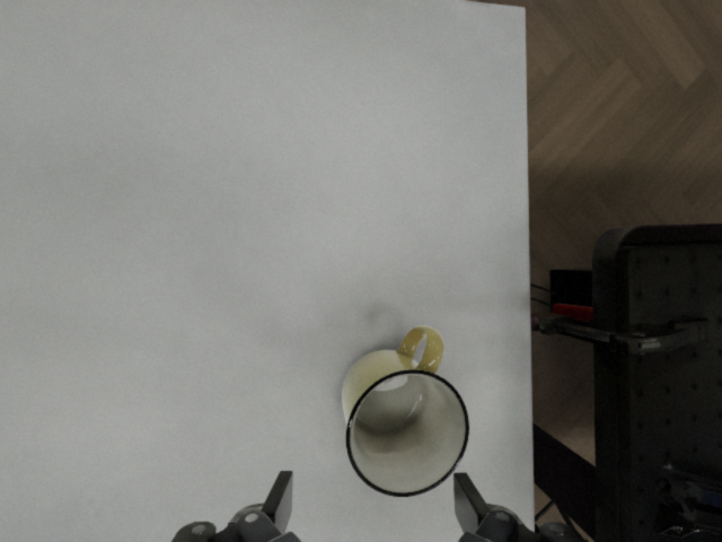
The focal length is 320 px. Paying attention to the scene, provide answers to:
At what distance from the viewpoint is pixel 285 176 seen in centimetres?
31.0

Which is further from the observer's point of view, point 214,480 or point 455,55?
point 455,55

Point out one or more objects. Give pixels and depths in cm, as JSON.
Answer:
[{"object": "yellow mug", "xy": [408, 396], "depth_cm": 32.2}]

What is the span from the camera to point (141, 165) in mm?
289

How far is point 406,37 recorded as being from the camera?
32.7 centimetres

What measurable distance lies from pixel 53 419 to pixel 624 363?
51.0cm

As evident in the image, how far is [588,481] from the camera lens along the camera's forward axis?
0.42m

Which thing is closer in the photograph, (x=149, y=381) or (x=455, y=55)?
(x=149, y=381)

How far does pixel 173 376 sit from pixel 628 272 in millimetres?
421

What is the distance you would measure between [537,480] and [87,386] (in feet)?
2.01

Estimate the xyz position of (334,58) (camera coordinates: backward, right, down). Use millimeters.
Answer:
(-316, -26, -207)

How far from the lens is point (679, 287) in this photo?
0.982 feet

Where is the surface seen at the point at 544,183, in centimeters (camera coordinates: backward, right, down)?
(-117.3, 65.9, -31.5)

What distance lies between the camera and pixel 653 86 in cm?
124.4

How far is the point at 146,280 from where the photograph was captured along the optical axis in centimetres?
29.1

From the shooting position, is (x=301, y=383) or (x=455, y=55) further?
(x=455, y=55)

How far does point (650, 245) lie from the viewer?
1.009ft

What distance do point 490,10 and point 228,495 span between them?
552 mm
